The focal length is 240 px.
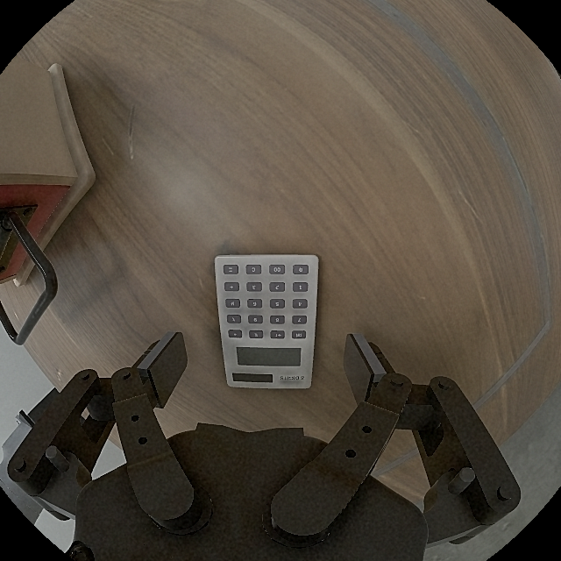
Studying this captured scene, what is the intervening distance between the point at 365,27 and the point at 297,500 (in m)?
0.221

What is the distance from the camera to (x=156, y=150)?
112 mm

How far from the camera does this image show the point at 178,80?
0.327 feet

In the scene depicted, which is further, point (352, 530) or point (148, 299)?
point (148, 299)

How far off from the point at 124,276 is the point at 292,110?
14.3cm

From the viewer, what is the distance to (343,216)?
12.4 cm

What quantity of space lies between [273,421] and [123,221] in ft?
0.579

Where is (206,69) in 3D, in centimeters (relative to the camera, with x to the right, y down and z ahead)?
(-4.4, -12.5, 9.9)

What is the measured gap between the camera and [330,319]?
0.140 metres

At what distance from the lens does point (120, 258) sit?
0.425ft

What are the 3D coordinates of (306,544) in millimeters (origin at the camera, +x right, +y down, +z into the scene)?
(5, 50, 25)

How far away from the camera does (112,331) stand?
0.144 m

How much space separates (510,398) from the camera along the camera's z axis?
0.174 metres

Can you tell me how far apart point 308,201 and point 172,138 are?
8.7 cm

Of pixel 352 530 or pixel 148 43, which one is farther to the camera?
pixel 148 43

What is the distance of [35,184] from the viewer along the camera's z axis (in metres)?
0.076

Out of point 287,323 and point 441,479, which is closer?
point 441,479
